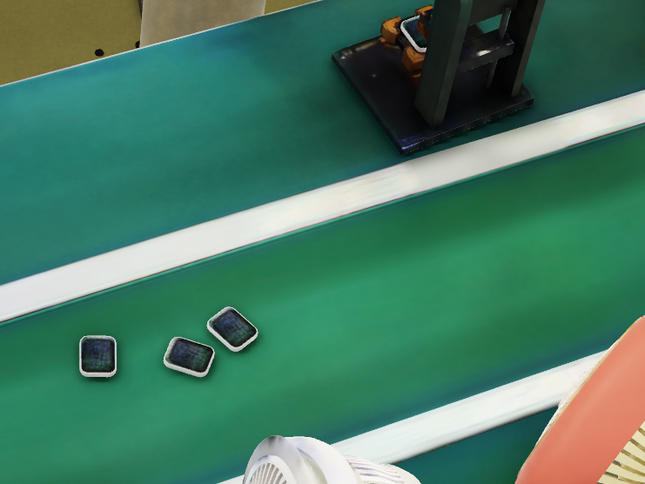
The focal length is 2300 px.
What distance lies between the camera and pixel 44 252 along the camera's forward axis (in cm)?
244.8

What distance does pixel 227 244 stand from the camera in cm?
248.1

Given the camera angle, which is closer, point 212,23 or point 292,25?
point 292,25

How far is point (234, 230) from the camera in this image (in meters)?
2.49

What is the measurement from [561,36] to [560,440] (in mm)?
739

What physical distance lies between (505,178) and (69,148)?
1.601 ft

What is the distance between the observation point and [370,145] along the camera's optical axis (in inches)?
101.85

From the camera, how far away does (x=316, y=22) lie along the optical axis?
2690mm

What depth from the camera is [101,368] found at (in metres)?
2.36

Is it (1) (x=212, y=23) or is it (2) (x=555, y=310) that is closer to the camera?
(2) (x=555, y=310)

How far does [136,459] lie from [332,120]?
0.50 meters

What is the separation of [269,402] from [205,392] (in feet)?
0.22

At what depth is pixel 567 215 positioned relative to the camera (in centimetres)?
256.1

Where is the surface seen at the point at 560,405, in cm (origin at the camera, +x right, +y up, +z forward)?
(23.1, -15.9, 222.7)

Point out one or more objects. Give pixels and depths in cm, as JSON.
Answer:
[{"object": "coral desk fan", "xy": [611, 457], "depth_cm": 211.7}, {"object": "black press fixture", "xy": [404, 96], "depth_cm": 261.7}]

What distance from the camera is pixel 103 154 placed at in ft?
8.32

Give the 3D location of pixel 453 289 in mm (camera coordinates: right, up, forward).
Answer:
(142, -51, 2482)

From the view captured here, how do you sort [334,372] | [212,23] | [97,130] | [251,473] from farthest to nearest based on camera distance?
[212,23] > [97,130] > [334,372] > [251,473]
